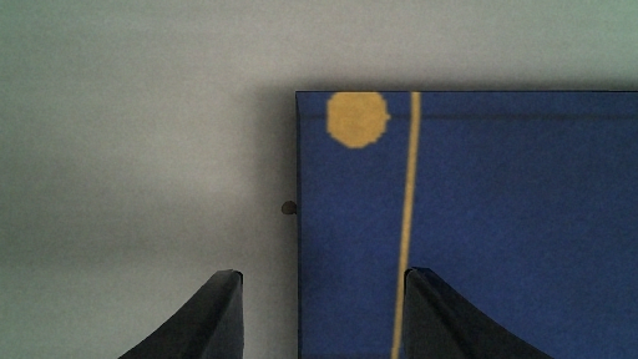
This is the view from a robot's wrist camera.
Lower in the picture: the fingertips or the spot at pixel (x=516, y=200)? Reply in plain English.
In the picture, the fingertips appear lower than the spot at pixel (x=516, y=200).
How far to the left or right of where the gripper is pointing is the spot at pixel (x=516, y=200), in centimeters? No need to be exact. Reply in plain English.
The lateral shift required before the jaws line up with the spot at pixel (x=516, y=200) is 5 centimeters right.
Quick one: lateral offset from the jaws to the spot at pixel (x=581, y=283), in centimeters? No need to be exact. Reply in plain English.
The arm's lateral step to align the jaws with the spot at pixel (x=581, y=283) is 8 centimeters right.
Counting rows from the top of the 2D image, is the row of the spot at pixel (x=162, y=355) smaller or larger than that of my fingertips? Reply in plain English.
The row number is larger for the spot at pixel (x=162, y=355).
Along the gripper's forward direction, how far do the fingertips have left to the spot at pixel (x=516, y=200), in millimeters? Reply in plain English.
Along where the gripper points, the separation between its tips and the spot at pixel (x=516, y=200) is 16 millimeters.
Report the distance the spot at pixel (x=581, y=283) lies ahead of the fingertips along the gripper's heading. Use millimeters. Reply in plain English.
Depth-wise, along the approach, the spot at pixel (x=581, y=283) lies in front of the fingers by 17 millimeters.
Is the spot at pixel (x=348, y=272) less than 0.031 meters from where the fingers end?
yes
